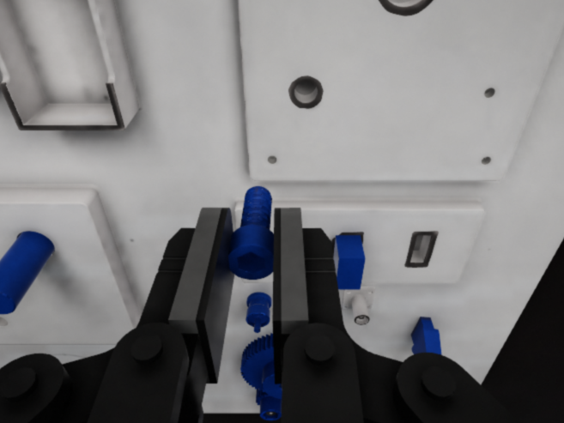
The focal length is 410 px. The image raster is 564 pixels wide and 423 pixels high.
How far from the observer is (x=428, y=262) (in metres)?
0.207

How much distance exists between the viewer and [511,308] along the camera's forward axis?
0.241 meters

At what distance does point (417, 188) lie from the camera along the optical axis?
7.46 inches

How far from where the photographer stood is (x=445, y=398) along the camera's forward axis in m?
0.060

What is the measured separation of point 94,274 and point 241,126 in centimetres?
11.0

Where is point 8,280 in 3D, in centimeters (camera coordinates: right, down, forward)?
(-11.3, 2.9, 16.8)

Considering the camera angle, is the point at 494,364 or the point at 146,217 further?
the point at 494,364

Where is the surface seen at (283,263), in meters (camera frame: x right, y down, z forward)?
(0.000, 0.011, 0.085)

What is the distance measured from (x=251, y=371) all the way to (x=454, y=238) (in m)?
0.156

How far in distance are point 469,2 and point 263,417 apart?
0.890 feet

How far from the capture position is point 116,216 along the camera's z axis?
0.202m

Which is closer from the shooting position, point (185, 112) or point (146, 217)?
point (185, 112)

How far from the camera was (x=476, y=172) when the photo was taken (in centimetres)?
17.5

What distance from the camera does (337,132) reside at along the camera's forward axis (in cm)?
16.4

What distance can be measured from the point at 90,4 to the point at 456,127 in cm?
13.7

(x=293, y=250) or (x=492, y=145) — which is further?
(x=492, y=145)

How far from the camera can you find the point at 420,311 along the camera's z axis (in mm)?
243
